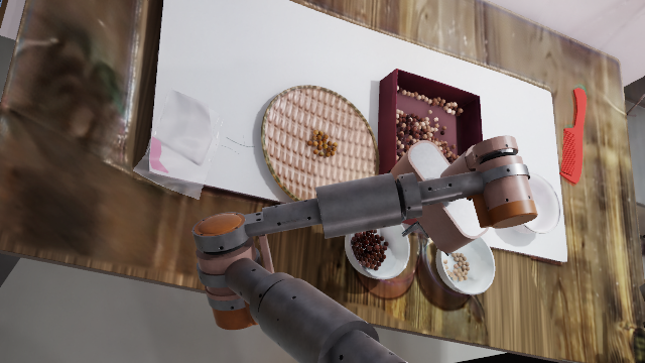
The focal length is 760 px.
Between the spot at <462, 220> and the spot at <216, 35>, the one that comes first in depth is the spot at <462, 220>.
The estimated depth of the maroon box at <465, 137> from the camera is 1.36 m.
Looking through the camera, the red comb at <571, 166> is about 1.50 m away.
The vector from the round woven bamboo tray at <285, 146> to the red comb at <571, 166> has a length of 0.65 m.
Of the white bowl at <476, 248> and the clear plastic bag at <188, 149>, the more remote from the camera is the white bowl.
